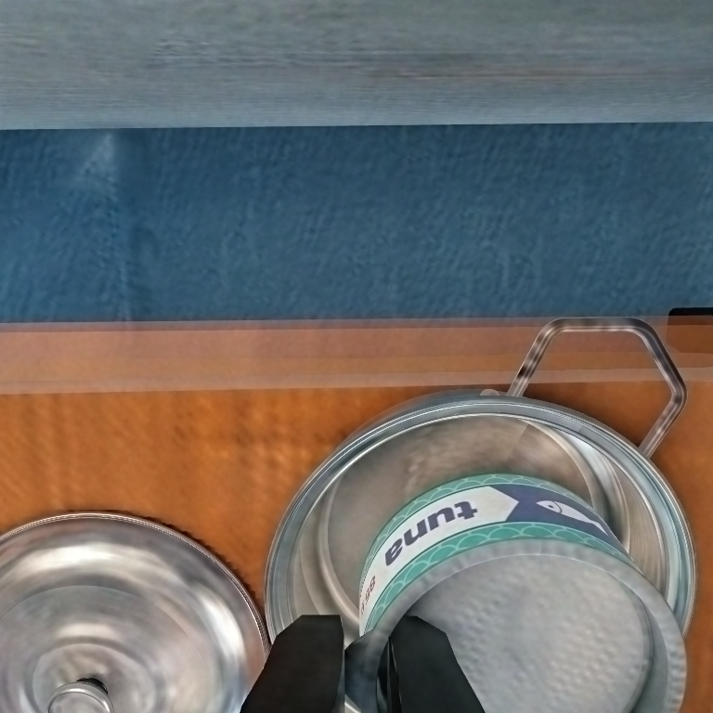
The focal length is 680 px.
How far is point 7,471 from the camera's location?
0.605 feet

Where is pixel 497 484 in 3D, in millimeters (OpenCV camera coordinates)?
(31, 28, 151)

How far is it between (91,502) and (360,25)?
14.4cm

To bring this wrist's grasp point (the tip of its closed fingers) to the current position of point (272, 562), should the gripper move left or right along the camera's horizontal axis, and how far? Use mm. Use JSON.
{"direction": "left", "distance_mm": 21}

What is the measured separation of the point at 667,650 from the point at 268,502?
102 millimetres

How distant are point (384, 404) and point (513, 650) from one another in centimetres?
6.6

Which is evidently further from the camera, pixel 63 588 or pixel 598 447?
pixel 63 588

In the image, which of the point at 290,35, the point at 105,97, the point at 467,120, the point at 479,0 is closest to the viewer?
the point at 479,0

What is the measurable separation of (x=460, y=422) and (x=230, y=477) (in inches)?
2.50

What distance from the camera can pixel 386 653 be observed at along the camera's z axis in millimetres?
142

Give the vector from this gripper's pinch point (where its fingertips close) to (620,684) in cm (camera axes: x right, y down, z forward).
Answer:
(5.4, 0.6, 0.3)

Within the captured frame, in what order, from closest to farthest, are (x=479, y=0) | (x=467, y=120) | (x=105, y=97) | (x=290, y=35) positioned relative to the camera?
1. (x=479, y=0)
2. (x=290, y=35)
3. (x=105, y=97)
4. (x=467, y=120)

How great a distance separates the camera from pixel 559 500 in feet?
0.485

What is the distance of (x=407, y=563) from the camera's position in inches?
5.43

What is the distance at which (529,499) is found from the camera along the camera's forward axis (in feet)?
0.476

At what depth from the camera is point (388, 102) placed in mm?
275

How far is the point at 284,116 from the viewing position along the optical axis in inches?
12.32

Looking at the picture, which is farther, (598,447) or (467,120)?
(467,120)

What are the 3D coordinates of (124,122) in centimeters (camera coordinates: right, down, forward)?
(-11.1, -11.2, 32.6)

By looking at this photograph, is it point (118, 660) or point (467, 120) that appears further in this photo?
point (467, 120)

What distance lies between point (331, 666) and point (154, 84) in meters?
0.194

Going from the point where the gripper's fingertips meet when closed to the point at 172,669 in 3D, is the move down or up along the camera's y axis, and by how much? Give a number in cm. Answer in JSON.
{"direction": "down", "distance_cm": 2.1}

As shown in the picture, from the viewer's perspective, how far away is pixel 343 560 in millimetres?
191

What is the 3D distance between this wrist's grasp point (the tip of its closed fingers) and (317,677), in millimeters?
25

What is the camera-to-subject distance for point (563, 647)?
0.468ft

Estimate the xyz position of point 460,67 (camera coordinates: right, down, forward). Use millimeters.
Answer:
(32, -89, 210)

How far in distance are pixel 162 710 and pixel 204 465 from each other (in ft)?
0.230
